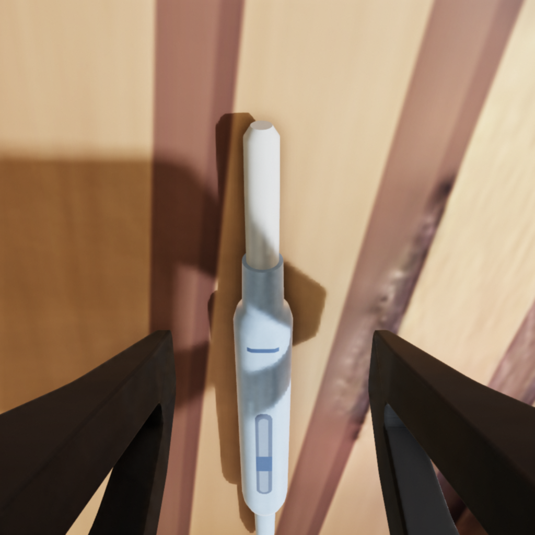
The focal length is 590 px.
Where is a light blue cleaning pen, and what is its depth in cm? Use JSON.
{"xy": [264, 316], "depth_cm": 11.4}
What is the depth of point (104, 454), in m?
0.070
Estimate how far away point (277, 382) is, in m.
0.124
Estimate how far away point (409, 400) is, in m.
0.084
